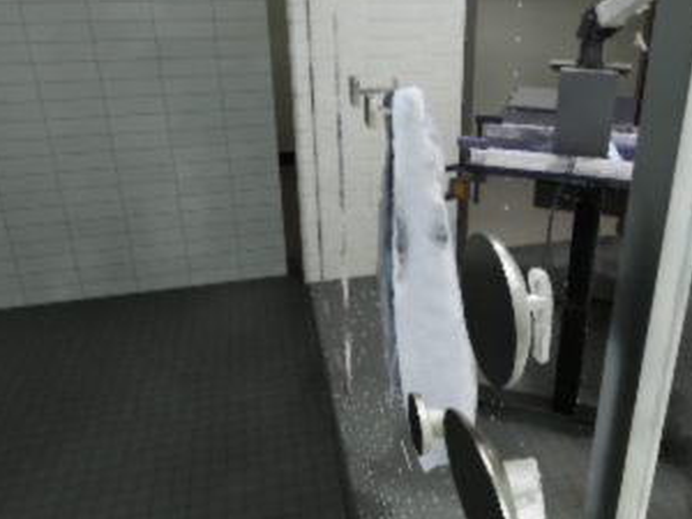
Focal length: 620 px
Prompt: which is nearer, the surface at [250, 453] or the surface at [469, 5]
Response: surface at [250, 453]

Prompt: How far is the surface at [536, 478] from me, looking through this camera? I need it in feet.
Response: 2.0

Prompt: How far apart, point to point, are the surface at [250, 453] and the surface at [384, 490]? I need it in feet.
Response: 1.5

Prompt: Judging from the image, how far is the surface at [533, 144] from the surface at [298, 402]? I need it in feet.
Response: 3.9

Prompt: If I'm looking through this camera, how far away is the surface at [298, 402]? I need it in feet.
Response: 7.4

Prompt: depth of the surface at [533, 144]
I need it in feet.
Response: 5.7

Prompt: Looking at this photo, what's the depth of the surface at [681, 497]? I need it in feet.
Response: 5.8

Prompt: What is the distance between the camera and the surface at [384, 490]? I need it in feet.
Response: 6.2

